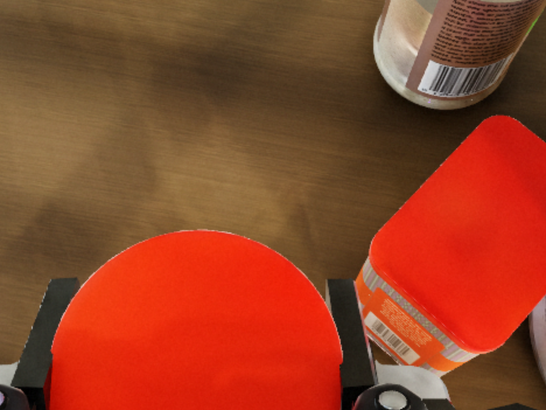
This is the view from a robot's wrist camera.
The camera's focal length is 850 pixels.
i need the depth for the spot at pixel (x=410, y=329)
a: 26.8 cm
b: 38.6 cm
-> a
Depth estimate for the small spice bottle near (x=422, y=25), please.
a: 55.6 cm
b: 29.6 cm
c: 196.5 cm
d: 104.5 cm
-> b
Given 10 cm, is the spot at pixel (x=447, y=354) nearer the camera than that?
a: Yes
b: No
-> b
